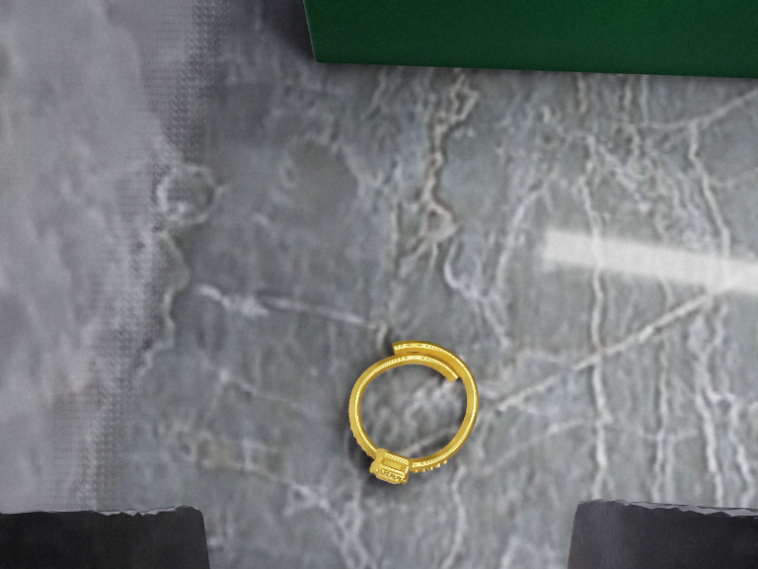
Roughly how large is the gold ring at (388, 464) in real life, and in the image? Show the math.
True span ~ 2.2 cm
Edges: (368, 455), (461, 359)
Apparent span = sqrt((461 - 368)**2 + (455 - 359)**2) = 134 px
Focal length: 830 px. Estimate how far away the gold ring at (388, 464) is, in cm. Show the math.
Distance from the camera = focal length * true span / apparent span = 830 * 2.2 / 134 = 13.6 cm
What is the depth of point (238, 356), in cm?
14.3
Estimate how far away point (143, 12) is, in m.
0.154
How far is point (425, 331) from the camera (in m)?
0.143
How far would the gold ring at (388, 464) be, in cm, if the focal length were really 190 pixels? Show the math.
Distance from the camera = focal length * true span / apparent span = 190 * 2.2 / 134 = 3.1 cm
